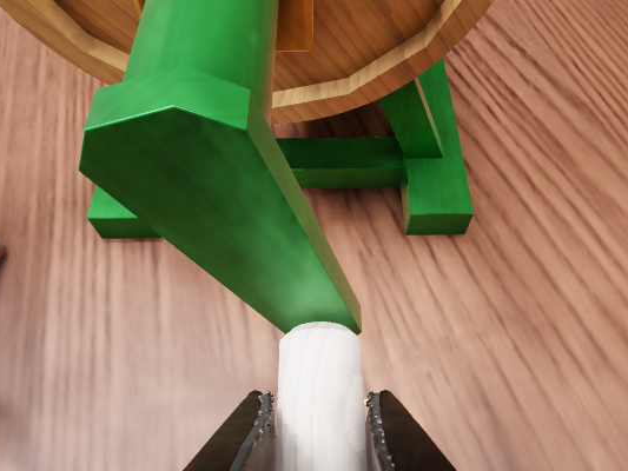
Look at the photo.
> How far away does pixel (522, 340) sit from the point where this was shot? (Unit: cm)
Approx. 16.5cm.
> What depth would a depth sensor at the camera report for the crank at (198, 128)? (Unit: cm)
Approx. 5.0cm.
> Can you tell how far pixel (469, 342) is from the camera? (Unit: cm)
Approx. 16.6cm.
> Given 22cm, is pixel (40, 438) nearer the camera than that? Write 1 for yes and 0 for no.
1
